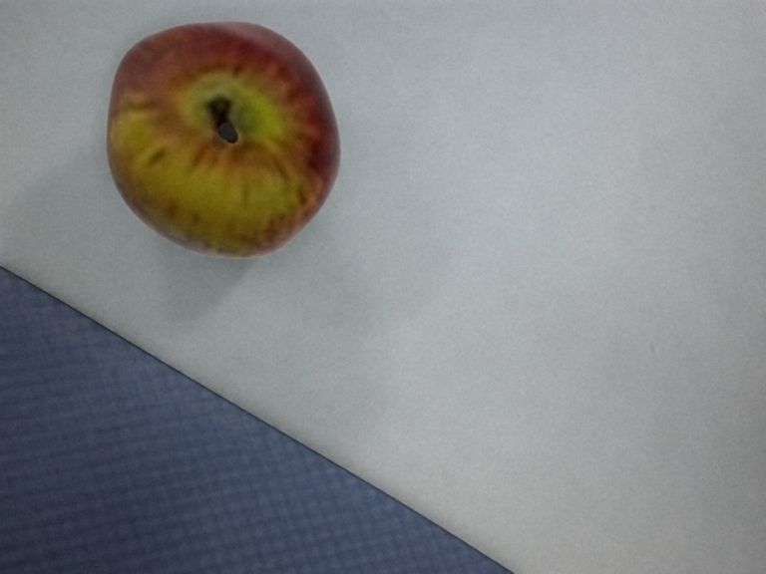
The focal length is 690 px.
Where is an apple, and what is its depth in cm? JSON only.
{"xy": [222, 129], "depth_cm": 19.8}
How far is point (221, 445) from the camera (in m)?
0.244
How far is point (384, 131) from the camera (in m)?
0.283
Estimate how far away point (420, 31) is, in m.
0.295
